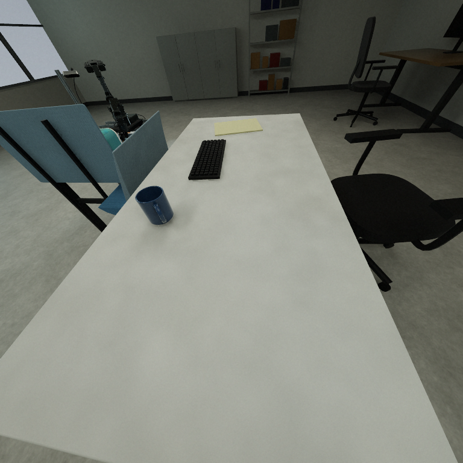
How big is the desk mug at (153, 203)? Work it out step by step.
Physical size: about 12.5 cm
Endpoints: (145, 187), (164, 224)
Apparent size = sqrt((164 - 145)^2 + (224 - 187)^2) = 42 px
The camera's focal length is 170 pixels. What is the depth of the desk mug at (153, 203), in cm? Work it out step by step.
Depth = focal length * physical size / apparent size = 170 * 12.5 / 42 = 50.6 cm
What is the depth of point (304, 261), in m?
0.409
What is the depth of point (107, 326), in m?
0.347
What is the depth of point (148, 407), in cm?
26.5
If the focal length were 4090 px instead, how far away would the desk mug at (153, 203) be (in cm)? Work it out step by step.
Depth = focal length * physical size / apparent size = 4090 * 12.5 / 42 = 1217.3 cm
